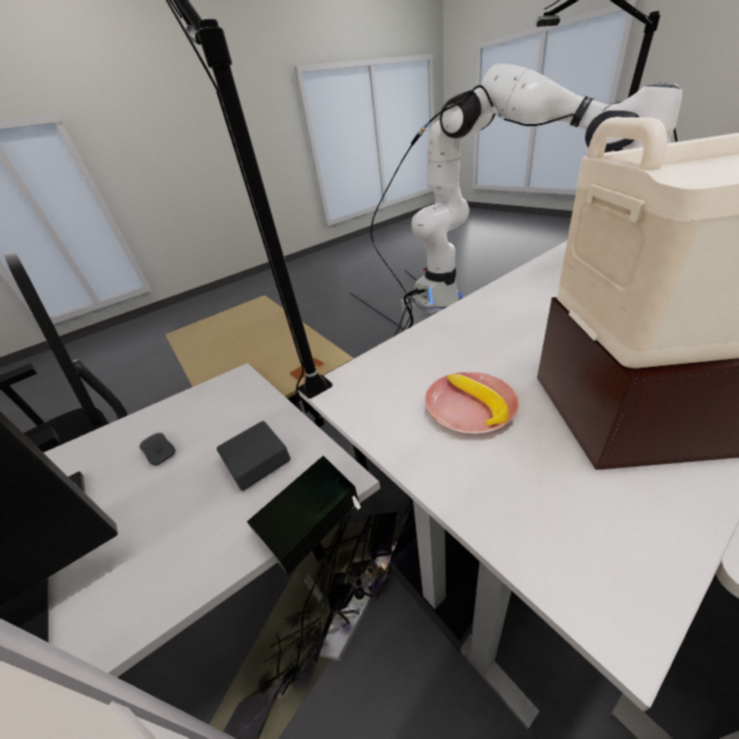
Determine whether the brown chest at (676, 429) or the yellow banana at (469, 388) is closer to the camera. Answer in a sentence.
Pretty sure it's the brown chest.
Depth of the mouse at (165, 448) from the viewer in cm? A rough figure will do. Answer in a sentence.
The mouse at (165, 448) sits about 84 cm away.
Which is nearest the camera out of the small computer at (253, 452) and the surface at (575, 658)? Answer in a sentence.
The closer one is the small computer at (253, 452).
Of the two, the surface at (475, 577) and the surface at (647, 295), which one is farther back? Answer in a sentence.
The farther one is the surface at (475, 577).
Given the surface at (425, 561) and the surface at (364, 458), return the one closer to the camera. Answer in a sentence.
The nearer one is the surface at (425, 561).
Compute the depth of the surface at (626, 411) in camera coordinates. I need it in cm. A rough figure will do. Answer in a sentence.
The camera is 54 cm from the surface at (626, 411).
